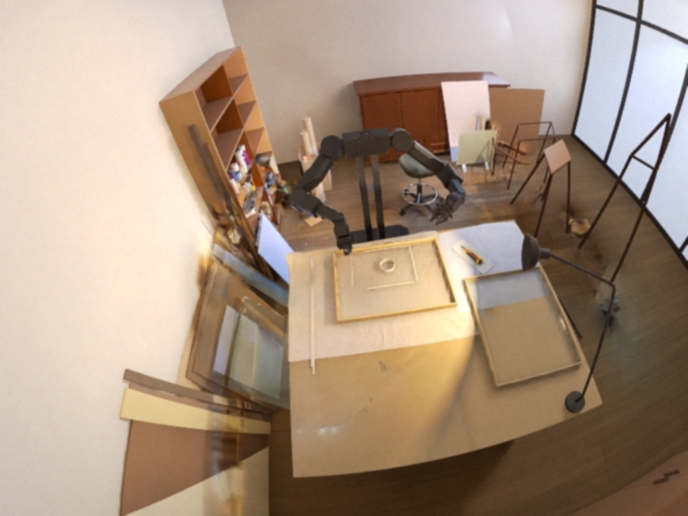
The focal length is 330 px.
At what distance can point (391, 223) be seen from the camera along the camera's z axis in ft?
10.49

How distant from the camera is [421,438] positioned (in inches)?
44.86

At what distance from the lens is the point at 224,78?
2144mm

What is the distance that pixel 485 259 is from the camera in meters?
1.68

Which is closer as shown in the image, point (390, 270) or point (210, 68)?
point (390, 270)

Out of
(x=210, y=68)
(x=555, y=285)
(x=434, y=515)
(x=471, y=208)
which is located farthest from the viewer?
(x=471, y=208)

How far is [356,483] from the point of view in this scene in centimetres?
170.8

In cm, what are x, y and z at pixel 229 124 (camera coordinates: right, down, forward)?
(-94.9, -111.3, 244.4)

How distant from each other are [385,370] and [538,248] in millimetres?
821

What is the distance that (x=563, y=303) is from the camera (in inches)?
89.32

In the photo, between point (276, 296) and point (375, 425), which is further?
point (276, 296)

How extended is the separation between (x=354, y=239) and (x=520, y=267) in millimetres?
932

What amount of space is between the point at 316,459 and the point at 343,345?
0.54m

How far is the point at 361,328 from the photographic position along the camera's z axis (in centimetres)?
152.6

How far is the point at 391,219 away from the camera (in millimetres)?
3242

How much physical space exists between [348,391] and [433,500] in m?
1.07

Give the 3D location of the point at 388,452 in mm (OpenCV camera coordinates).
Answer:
(175, 768, 1122)
